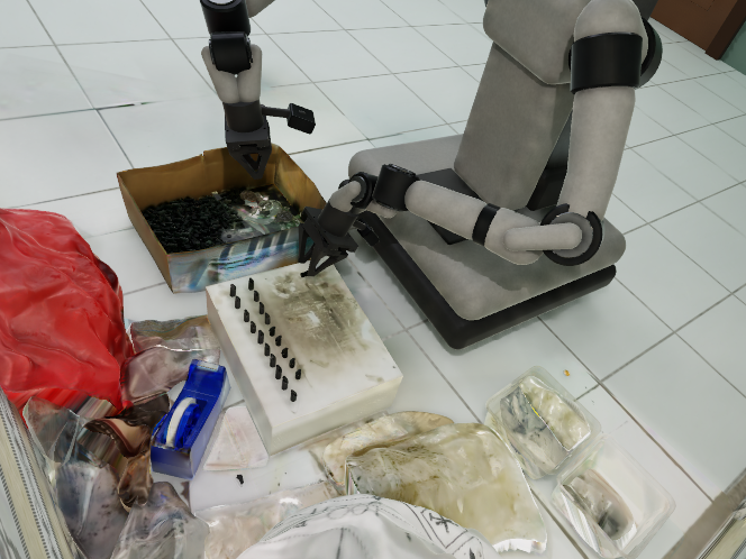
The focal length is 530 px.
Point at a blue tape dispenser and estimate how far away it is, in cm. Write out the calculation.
Pixel: (188, 459)
Opposite edges: (166, 474), (212, 363)
Apparent size = √((212 - 166)² + (474 - 363)²) = 120 px
True size ≈ 17.6 cm
Distance = focal length × true size / apparent size = 530 × 17.6 / 120 = 77.7 cm
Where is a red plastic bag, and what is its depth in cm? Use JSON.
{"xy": [42, 287], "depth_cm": 76.6}
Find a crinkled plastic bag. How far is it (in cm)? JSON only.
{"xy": [145, 556], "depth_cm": 69.9}
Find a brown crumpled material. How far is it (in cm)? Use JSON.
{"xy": [116, 448], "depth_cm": 76.5}
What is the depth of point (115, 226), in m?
1.092
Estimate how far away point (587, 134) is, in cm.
69.9
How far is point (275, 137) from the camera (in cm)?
141.8
